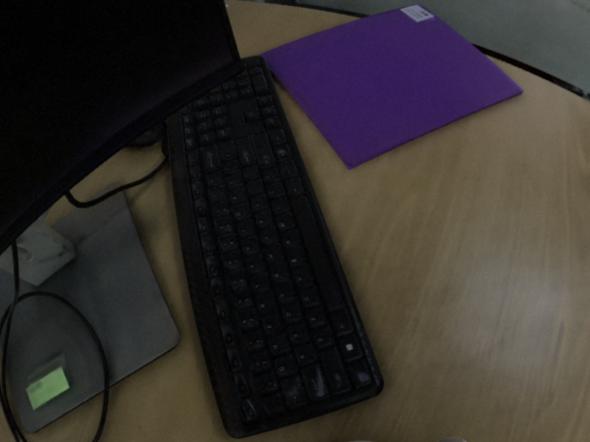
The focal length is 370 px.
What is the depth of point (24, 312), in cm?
32.1
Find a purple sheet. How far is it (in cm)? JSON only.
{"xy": [360, 95], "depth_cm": 42.0}
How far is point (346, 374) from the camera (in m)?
0.297
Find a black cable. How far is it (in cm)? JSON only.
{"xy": [98, 435], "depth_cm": 27.3}
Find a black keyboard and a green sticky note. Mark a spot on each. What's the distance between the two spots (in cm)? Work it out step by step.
Black keyboard: at (237, 260), depth ≈ 32.4 cm
Green sticky note: at (53, 386), depth ≈ 29.0 cm
Difference in the image plane ≈ 24.9 cm
Depth difference = 32.4 - 29.0 = 3.4 cm
Distance = √(difference in the image plane² + depth difference²) = √(24.9² + 3.4²) = 25.1 cm
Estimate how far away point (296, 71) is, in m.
0.436
